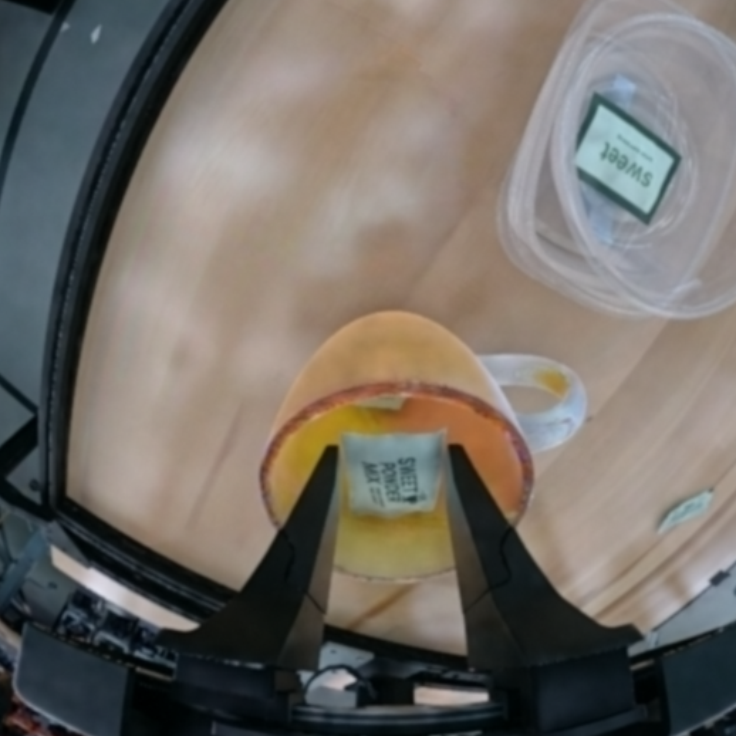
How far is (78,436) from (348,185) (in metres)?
0.265

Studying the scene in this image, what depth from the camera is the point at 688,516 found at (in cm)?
26.9

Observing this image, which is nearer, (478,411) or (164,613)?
(478,411)

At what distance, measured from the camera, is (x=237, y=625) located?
68 mm

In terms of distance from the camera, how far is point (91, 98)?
80.2 cm

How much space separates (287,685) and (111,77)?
137.0 cm

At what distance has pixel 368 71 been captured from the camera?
14.7cm

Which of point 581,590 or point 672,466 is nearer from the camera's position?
point 672,466

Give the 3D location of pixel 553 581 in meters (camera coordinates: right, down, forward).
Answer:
(0.166, 0.197, 0.301)

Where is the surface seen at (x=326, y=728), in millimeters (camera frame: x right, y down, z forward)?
(-10, 81, 64)

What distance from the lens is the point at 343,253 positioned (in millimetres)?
186

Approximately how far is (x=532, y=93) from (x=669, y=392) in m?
0.205

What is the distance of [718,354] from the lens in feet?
0.656

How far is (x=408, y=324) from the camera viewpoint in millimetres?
142

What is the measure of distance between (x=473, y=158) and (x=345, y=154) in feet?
0.196

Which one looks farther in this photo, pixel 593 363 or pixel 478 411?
pixel 593 363

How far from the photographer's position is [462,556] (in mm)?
103
